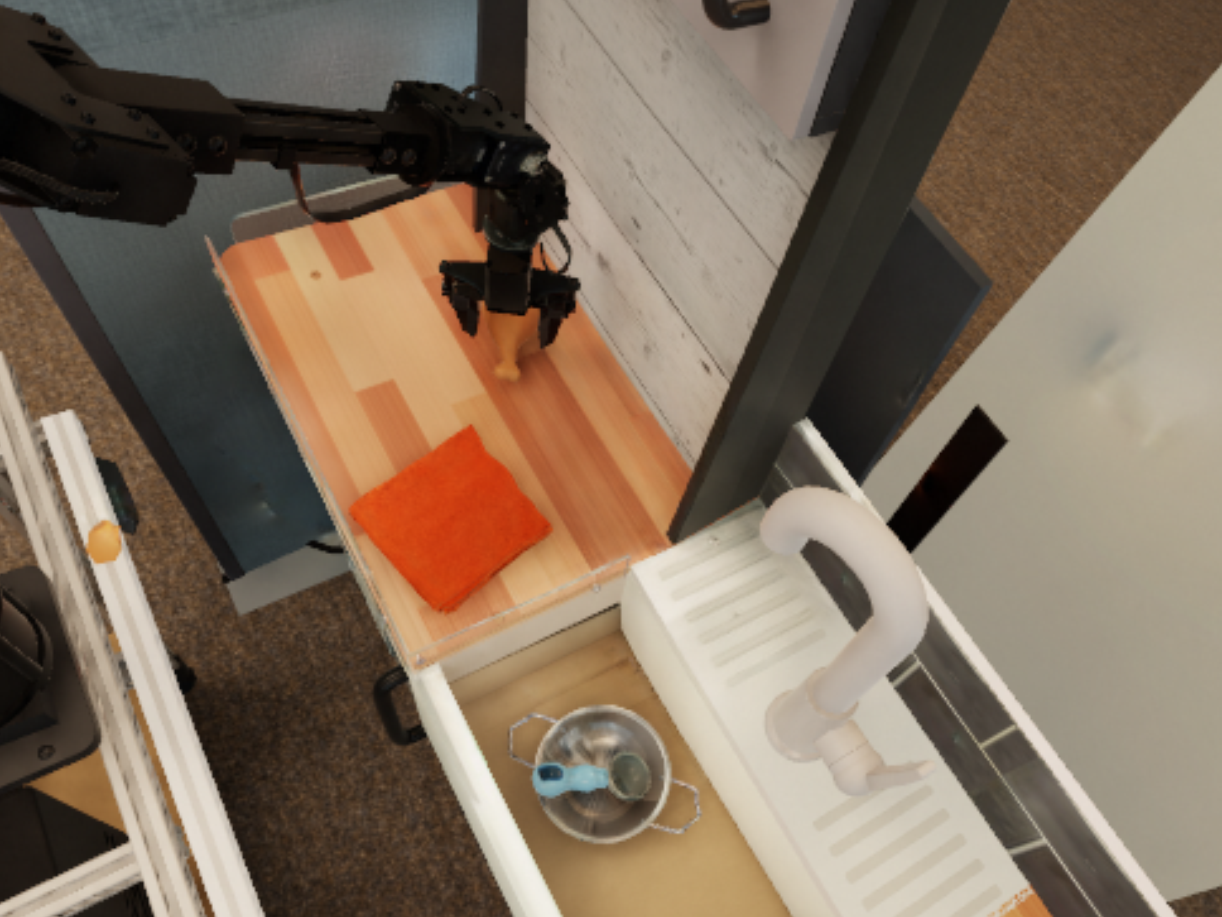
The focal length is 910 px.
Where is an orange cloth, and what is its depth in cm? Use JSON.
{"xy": [427, 524], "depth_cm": 63.5}
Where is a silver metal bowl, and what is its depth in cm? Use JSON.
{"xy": [592, 824], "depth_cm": 65.7}
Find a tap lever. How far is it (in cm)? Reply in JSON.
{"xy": [859, 774], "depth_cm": 54.6}
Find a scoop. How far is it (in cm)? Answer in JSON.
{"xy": [624, 769], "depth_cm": 67.6}
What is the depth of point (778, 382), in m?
0.537
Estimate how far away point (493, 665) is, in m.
0.674
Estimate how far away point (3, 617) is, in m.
0.490
